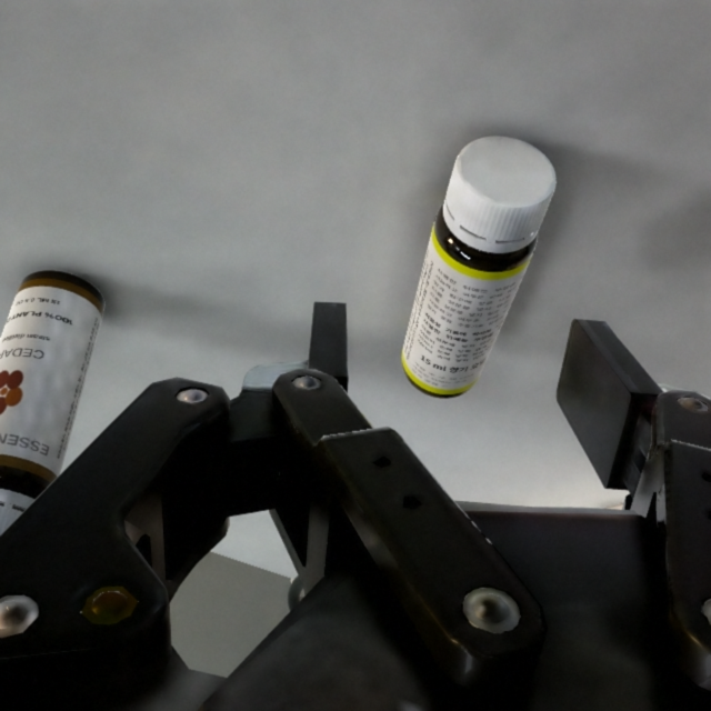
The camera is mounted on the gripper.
The camera depth at the spot at (143, 306) is 21.7 centimetres.
Looking at the white bottle at pixel (470, 279) and the spot at (213, 322), the camera sits closer to the white bottle at pixel (470, 279).
Looking through the camera, the spot at (168, 504) is about 12.0 centimetres away.
